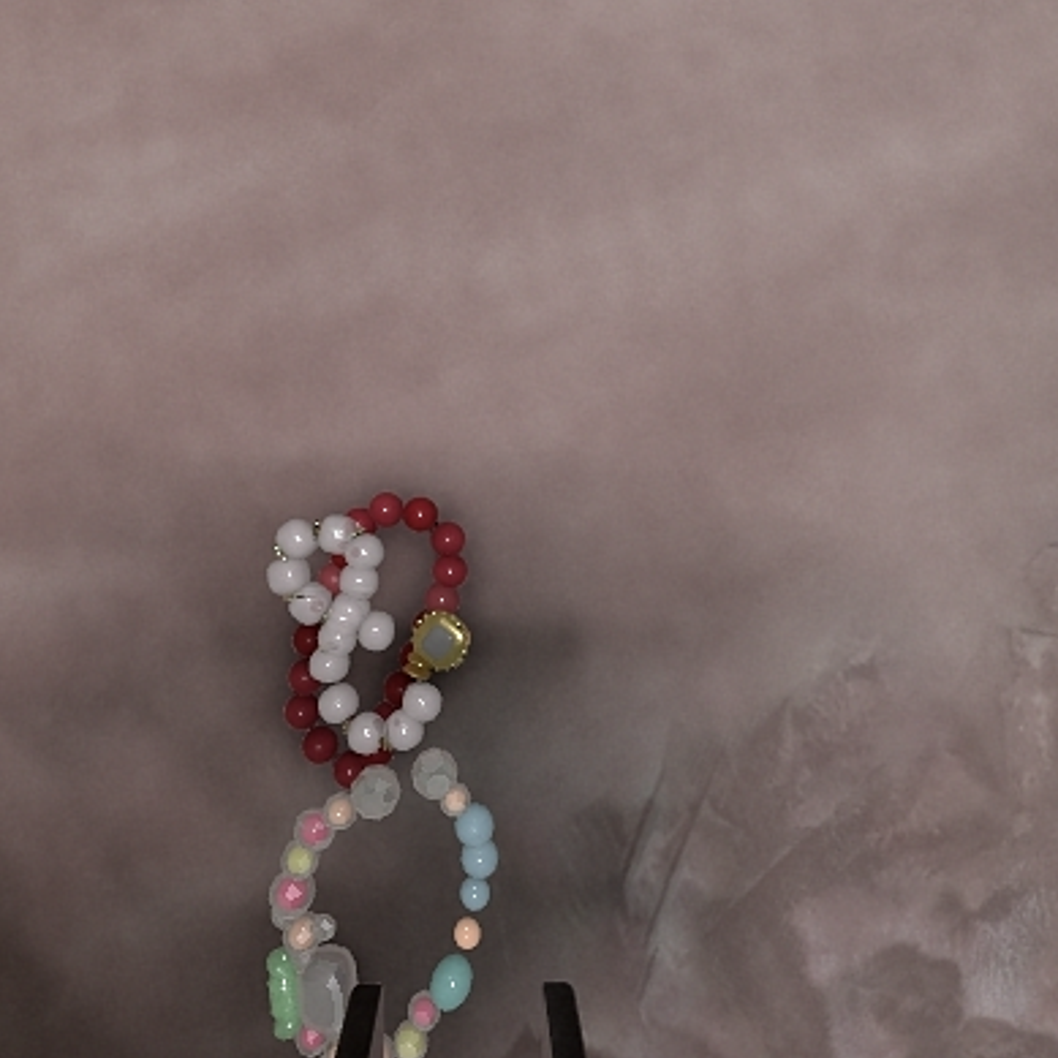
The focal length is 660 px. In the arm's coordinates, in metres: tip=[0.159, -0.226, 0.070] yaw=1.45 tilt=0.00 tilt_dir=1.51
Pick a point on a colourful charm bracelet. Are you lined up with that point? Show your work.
Colourful charm bracelet: pixel (295, 991)
Going straight down, the gripper lands at: (468, 867)
Error right in the picture ≈ -0.047 m
Error up in the picture ≈ -0.027 m
Picture right, in the arm's axes = (cos(yaw), sin(yaw)) = (cos(1.45), sin(1.45)) = (0.121, 0.993)
Picture up, in the arm's axes = (-sin(yaw), cos(yaw)) = (-0.993, 0.121)
Move = error right · picture right + error up · picture up = -0.047 · (0.121, 0.993) + (-0.027) · (-0.993, 0.121) = (0.021, -0.050) m
Goal = tip + move = (0.159, -0.226) + (0.021, -0.050) = (0.180, -0.276) m
Distance to move = √(0.021² + (-0.050)²) = 0.054 m
Lined up (within 0.02 m)? 0.054 ≥ 0.02, so no
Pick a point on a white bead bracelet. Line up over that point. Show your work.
White bead bracelet: pixel (401, 732)
Going straight down, the gripper lands at: (468, 867)
Error right in the picture ≈ -0.018 m
Error up in the picture ≈ 0.045 m
Picture right, in the arm's axes = (cos(yaw), sin(yaw)) = (cos(1.45), sin(1.45)) = (0.121, 0.993)
Picture up, in the arm's axes = (-sin(yaw), cos(yaw)) = (-0.993, 0.121)
Move = error right · picture right + error up · picture up = -0.018 · (0.121, 0.993) + 0.045 · (-0.993, 0.121) = (-0.047, -0.012) m
Goal = tip + move = (0.159, -0.226) + (-0.047, -0.012) = (0.112, -0.238) m
Distance to move = √((-0.047)² + (-0.012)²) = 0.049 m
Lined up already (within 0.02 m)? 0.049 ≥ 0.02, so no
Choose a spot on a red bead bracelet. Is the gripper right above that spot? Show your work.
Red bead bracelet: pixel (450, 564)
Going straight down, the gripper lands at: (468, 867)
Error right in the picture ≈ -0.005 m
Error up in the picture ≈ 0.088 m
Picture right, in the arm's axes = (cos(yaw), sin(yaw)) = (cos(1.45), sin(1.45)) = (0.121, 0.993)
Picture up, in the arm's axes = (-sin(yaw), cos(yaw)) = (-0.993, 0.121)
Move = error right · picture right + error up · picture up = -0.005 · (0.121, 0.993) + 0.088 · (-0.993, 0.121) = (-0.088, 0.006) m
Goal = tip + move = (0.159, -0.226) + (-0.088, 0.006) = (0.071, -0.220) m
Distance to move = √((-0.088)² + 0.006²) = 0.088 m
Lined up (within 0.02 m)? 0.088 ≥ 0.02, so no
